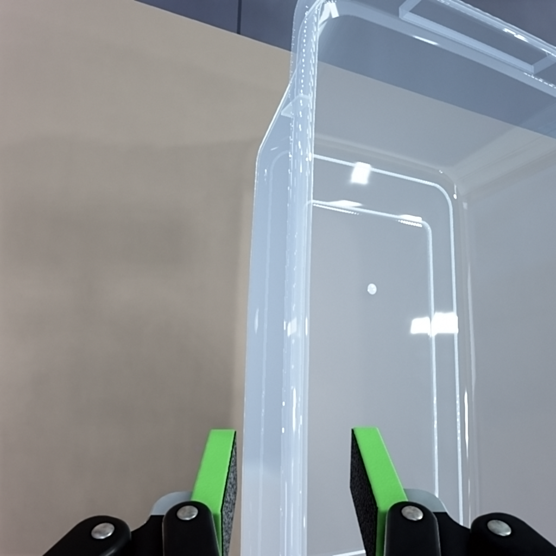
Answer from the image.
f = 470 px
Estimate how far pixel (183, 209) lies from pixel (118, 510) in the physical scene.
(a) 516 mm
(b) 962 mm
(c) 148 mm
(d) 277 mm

c

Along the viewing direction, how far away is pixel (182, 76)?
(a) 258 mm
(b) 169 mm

a

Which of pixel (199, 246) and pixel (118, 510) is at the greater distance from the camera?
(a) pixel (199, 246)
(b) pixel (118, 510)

a

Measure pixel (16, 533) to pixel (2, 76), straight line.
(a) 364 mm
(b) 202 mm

b

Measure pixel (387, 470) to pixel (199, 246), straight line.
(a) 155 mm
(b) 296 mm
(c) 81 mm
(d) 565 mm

a

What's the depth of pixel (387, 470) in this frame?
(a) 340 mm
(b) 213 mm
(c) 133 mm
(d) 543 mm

c

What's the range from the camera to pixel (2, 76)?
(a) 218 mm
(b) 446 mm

a

